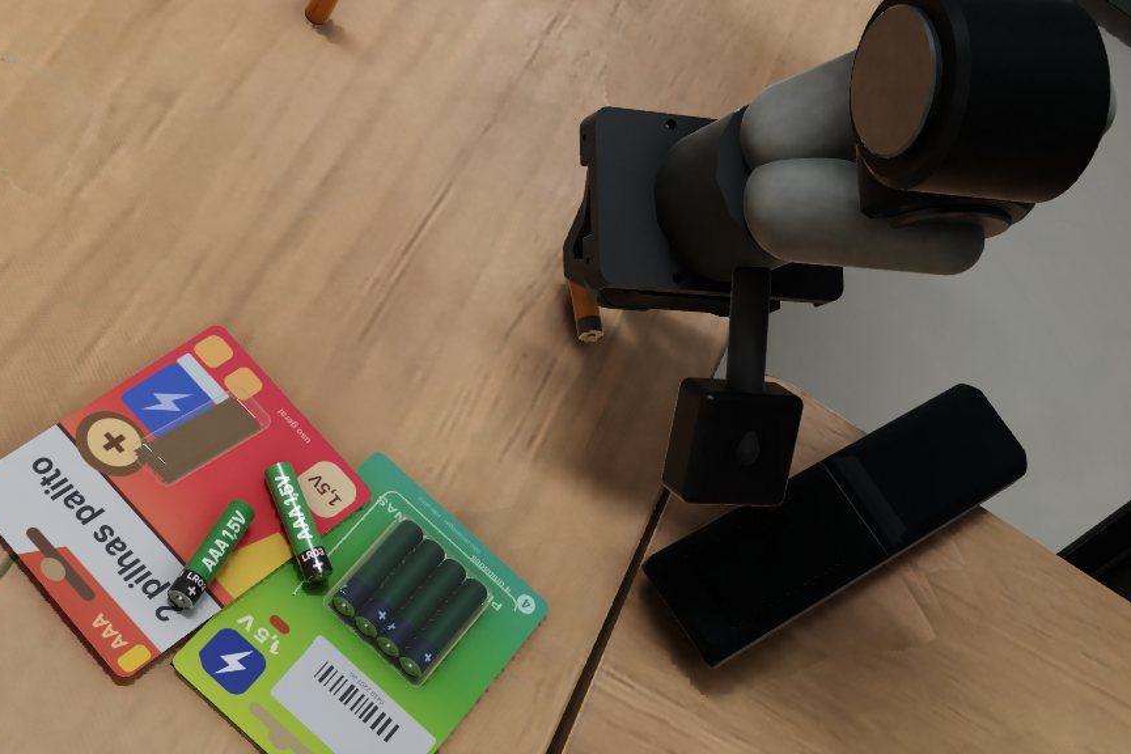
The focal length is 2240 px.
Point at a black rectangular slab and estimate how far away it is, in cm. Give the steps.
Location: (797, 550)
Opposite edges: (743, 524), (786, 595)
Size in the image = √((786 - 743)² + (595 - 524)²) = 83 px
Actual size ≈ 3.2 cm
Distance = focal length × actual size / size in the image = 2240 × 3.2 / 83 = 86.4 cm
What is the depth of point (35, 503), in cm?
75.5
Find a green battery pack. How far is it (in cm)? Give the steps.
Location: (431, 613)
Opposite edges: (282, 564), (457, 723)
Size in the image = √((457 - 282)² + (723 - 564)²) = 236 px
Actual size ≈ 8.3 cm
Distance = focal length × actual size / size in the image = 2240 × 8.3 / 236 = 78.8 cm
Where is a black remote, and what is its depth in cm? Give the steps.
Location: (957, 474)
Opposite edges: (807, 467), (871, 571)
Size in the image = √((871 - 807)² + (571 - 467)²) = 122 px
Actual size ≈ 4.9 cm
Distance = focal length × actual size / size in the image = 2240 × 4.9 / 122 = 90.0 cm
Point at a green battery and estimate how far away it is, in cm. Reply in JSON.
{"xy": [194, 589], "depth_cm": 75.5}
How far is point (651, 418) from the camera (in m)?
0.90
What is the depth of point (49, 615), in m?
0.74
